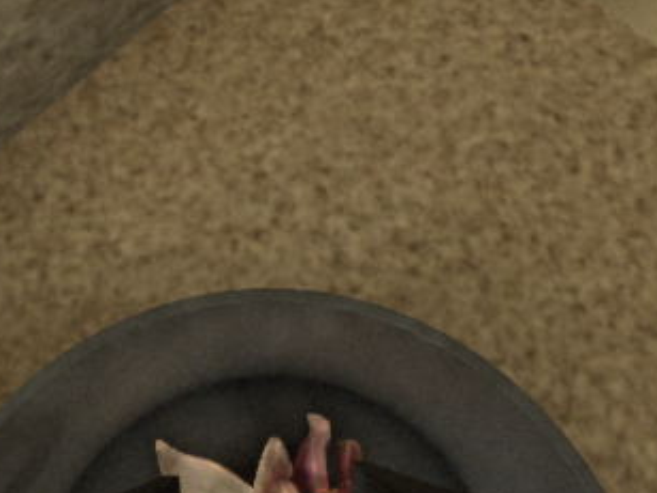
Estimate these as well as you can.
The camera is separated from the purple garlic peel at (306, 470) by 241 millimetres.
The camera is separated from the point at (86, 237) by 270 millimetres.
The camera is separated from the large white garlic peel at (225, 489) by 234 millimetres.
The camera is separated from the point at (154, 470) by 240 millimetres.
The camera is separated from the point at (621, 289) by 279 millimetres.
